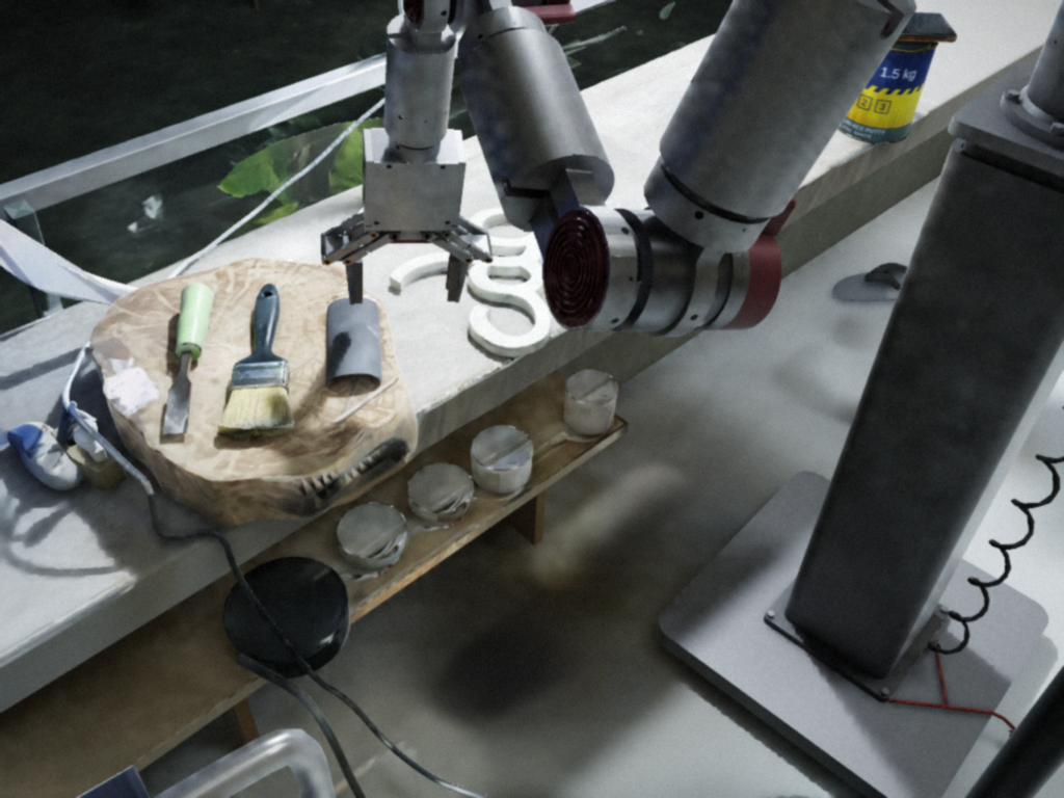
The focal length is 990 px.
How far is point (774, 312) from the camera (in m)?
2.02
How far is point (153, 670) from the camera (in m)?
1.01
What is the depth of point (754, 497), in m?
1.66
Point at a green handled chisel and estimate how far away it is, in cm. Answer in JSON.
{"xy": [194, 338], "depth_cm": 94.6}
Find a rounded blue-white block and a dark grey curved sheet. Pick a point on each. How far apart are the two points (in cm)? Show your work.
Rounded blue-white block: pixel (59, 466), depth ~ 90.9 cm
Dark grey curved sheet: pixel (349, 352), depth ~ 94.7 cm
Gap across the image ~ 27.8 cm
Depth gap = 94.7 - 90.9 = 3.8 cm
Distance = sqrt(gap across the image**2 + depth gap**2) = sqrt(27.8**2 + 3.8**2) = 28.1 cm
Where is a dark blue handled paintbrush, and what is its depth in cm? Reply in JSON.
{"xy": [256, 392], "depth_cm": 90.8}
